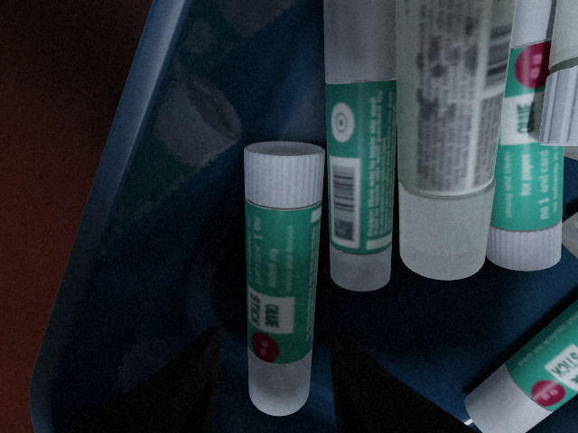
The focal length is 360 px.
Along the tool axis, the spot at pixel (105, 98) sits beyond the tool tip by 3cm.
The TCP must translate sideways to align with the spot at pixel (105, 98), by 5cm left.
In the end effector frame, the vertical misalignment between the approach axis and the spot at pixel (127, 59) is 8cm up.
The spot at pixel (10, 143) lies to the gripper's left.
Depth-wise, along the approach, the spot at pixel (127, 59) lies in front of the fingers by 3cm.
The left/right gap between the gripper fingers and the spot at pixel (127, 59) measures 4cm left.
